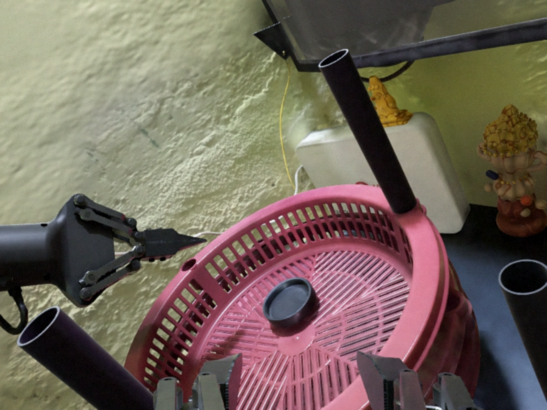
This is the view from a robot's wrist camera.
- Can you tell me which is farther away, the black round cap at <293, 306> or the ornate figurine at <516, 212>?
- The ornate figurine lies farther out.
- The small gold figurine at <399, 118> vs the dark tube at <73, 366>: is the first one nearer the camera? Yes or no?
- no
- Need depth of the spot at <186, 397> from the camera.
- It's 42.6 centimeters away.
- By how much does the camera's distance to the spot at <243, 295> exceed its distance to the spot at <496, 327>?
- Depth difference is 6.9 centimeters.
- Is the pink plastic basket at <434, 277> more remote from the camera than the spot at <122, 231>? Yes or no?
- no
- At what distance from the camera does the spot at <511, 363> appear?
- 41.2 centimeters.
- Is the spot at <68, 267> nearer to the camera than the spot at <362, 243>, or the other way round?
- Closer: the spot at <68, 267>
